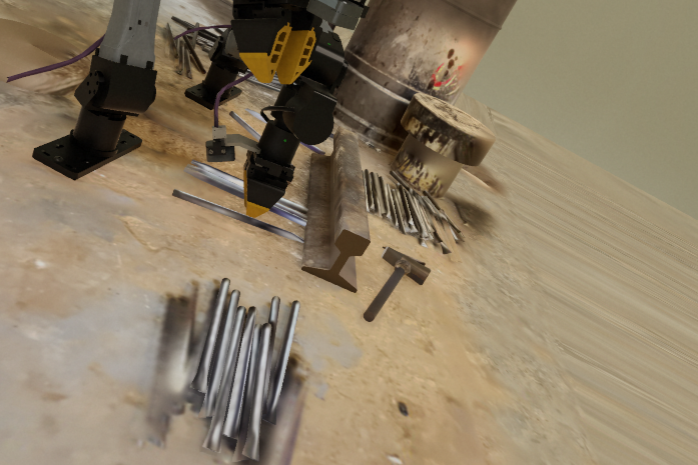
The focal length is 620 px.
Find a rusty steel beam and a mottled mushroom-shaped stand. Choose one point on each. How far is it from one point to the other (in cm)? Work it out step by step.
Rusty steel beam: pixel (343, 229), depth ≈ 88.9 cm
Mottled mushroom-shaped stand: pixel (424, 155), depth ≈ 147.9 cm
Gap in the image plane ≈ 27.4 cm
Depth gap = 147.9 − 88.9 = 59.0 cm
Straight-line distance = √(gap in the image plane² + depth gap²) = √(27.4² + 59.0²) = 65.1 cm
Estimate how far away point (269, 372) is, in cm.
67.9
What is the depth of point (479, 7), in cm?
150.8
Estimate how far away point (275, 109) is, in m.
0.844
